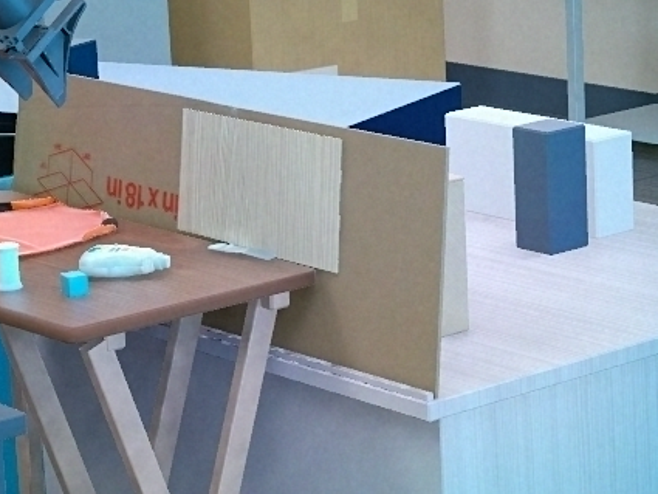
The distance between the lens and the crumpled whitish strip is 10.5 feet.
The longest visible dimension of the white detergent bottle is 0.3 feet.
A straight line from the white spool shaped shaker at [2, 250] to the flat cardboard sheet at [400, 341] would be 1.5 feet long.
